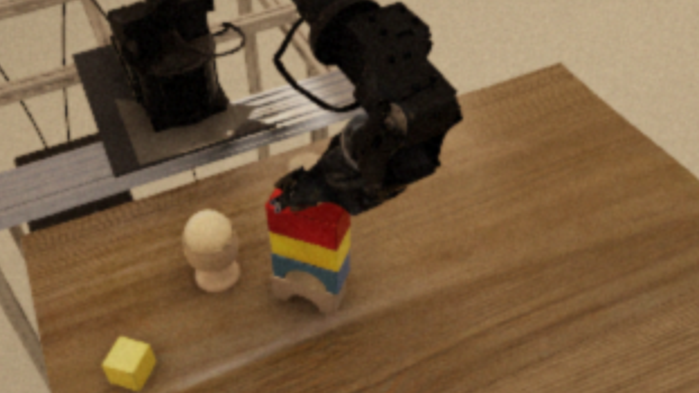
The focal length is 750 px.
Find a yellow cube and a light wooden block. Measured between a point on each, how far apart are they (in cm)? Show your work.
Yellow cube: at (122, 371), depth ≈ 60.8 cm
Light wooden block: at (309, 288), depth ≈ 64.9 cm
Offset in the image plane ≈ 16.4 cm
Depth offset = 64.9 - 60.8 = 4.1 cm
Straight-line distance = √(offset in the image plane² + depth offset²) = √(16.4² + 4.1²) = 16.9 cm
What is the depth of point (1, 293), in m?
1.034
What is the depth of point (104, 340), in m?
0.665
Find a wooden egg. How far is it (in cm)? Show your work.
Location: (212, 227)
Opposite edges: (184, 230), (230, 230)
Size in the image = 230 - 184 = 46 px
Real size ≈ 4.0 cm
Distance from the camera = focal length · real size / size in the image = 750 · 4.0 / 46 = 65.2 cm
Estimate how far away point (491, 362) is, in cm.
61.7
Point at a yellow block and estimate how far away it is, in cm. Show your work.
Location: (331, 261)
Opposite edges: (272, 252), (348, 250)
Size in the image = √((348 - 272)² + (252 - 250)²) = 76 px
Real size ≈ 6.5 cm
Distance from the camera = focal length · real size / size in the image = 750 · 6.5 / 76 = 64.1 cm
